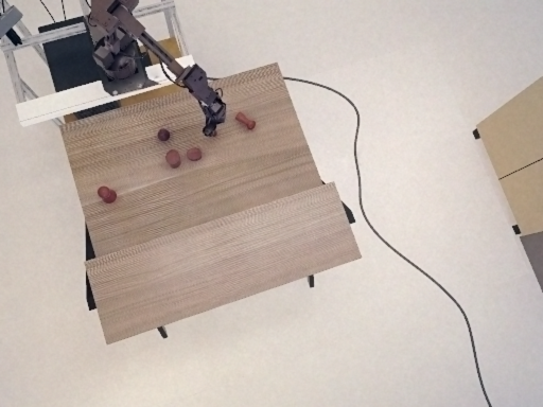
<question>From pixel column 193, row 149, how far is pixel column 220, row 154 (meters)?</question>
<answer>0.07 metres.</answer>
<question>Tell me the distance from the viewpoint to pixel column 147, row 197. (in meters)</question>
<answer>1.37 metres.</answer>
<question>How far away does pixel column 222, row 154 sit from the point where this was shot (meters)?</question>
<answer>1.41 metres.</answer>
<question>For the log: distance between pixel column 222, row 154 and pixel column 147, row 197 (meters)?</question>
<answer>0.23 metres.</answer>
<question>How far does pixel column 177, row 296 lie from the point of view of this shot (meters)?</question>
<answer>1.20 metres.</answer>
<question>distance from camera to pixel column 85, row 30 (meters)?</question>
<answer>1.47 metres.</answer>
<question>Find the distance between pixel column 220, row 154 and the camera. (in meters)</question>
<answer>1.41 metres.</answer>
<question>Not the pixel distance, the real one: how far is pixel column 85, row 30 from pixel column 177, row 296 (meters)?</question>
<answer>0.83 metres.</answer>
